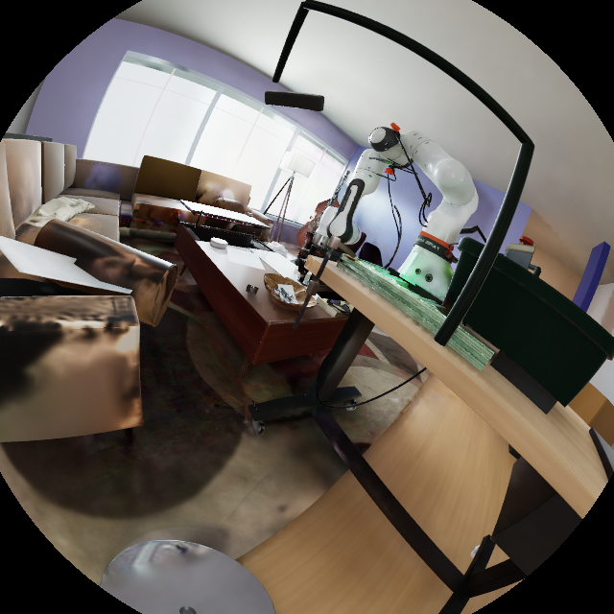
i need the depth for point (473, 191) 52.1 centimetres
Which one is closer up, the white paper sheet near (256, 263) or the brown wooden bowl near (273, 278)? The brown wooden bowl
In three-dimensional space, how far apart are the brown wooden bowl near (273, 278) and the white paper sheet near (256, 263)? 29.1 centimetres
